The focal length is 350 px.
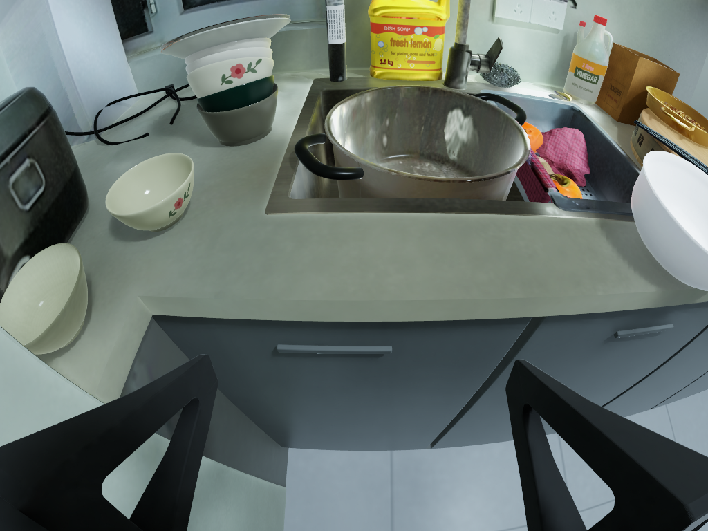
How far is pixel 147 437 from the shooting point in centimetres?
6.7

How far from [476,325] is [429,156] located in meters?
0.406

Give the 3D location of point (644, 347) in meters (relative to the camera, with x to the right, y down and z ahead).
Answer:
(0.479, 0.135, 0.418)

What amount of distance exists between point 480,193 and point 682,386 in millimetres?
1037

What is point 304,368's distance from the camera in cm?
43.1

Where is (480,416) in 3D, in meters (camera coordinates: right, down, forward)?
(0.258, 0.309, 0.630)

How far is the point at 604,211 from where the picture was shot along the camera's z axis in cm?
36.2

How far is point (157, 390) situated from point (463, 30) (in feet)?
2.301

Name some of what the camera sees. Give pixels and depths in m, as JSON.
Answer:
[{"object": "yellow dish soap jug", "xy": [419, 30], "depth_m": 0.539}, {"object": "silver steel pot", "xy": [382, 136], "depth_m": 0.610}, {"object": "white plate", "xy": [187, 34], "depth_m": 0.328}, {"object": "white floral bowl", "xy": [165, 179], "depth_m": 0.387}]

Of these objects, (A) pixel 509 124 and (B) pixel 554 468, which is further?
(A) pixel 509 124

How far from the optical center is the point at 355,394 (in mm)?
506

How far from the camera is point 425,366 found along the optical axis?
0.420m

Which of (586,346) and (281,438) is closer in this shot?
(586,346)

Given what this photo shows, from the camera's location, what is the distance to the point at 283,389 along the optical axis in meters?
0.500

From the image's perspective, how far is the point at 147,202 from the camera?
37.8cm

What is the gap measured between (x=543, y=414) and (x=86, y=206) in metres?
0.549

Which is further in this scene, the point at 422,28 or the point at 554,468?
the point at 422,28

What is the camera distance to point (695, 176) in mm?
319
